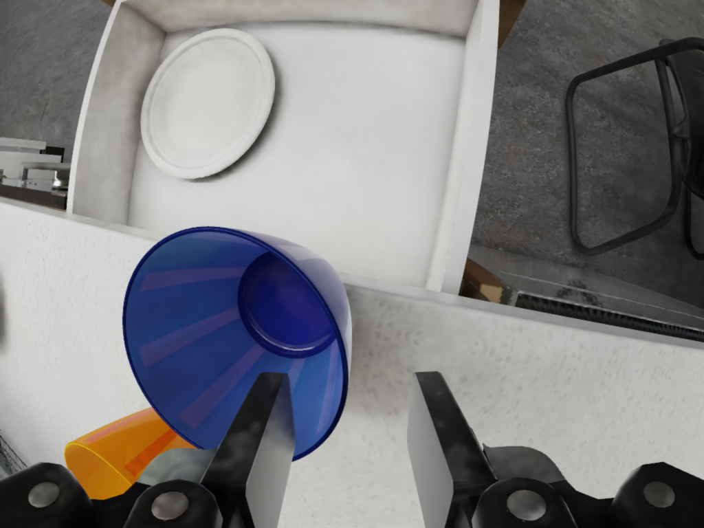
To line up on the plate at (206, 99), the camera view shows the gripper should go up.
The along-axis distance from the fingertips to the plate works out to 0.279 metres.
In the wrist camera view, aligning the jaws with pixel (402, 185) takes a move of 0.048 metres to the right and 0.068 metres up.
